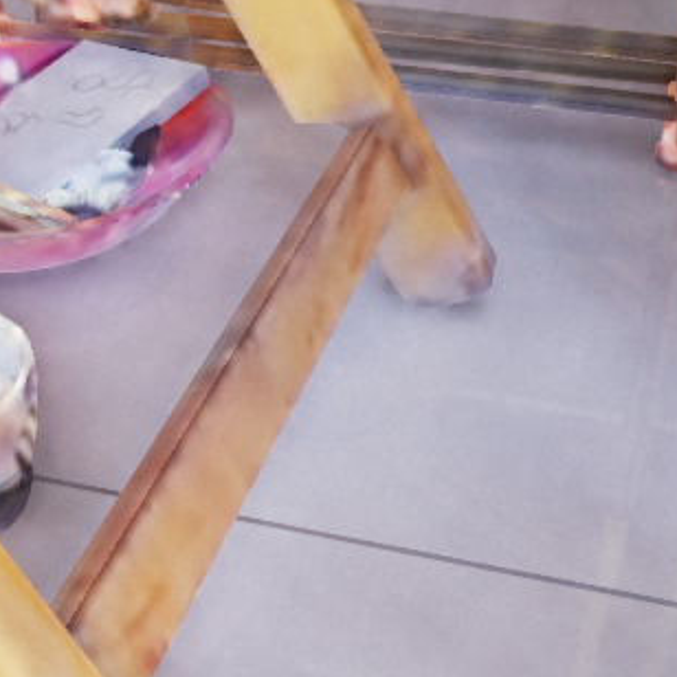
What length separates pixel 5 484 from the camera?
1.879 feet

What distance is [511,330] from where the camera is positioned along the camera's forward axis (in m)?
0.670

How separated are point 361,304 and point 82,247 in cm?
12.5

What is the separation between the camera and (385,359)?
65.1 cm

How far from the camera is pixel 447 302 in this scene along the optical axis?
26.78 inches

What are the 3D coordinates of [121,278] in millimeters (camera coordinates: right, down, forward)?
(-96, -27, 702)

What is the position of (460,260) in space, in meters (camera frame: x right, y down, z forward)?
(0.050, -0.032, 0.668)

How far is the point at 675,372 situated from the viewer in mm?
646

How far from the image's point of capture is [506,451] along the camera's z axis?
60.0 cm

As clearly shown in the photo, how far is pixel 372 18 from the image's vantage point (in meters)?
0.809

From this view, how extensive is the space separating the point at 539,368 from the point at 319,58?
15.1 centimetres

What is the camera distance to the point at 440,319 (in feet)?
2.219

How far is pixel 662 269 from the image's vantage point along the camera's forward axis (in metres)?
0.714

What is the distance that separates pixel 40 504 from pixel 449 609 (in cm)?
15.1

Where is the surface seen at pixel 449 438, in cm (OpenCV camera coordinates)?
(4.1, 3.7, 60.6)
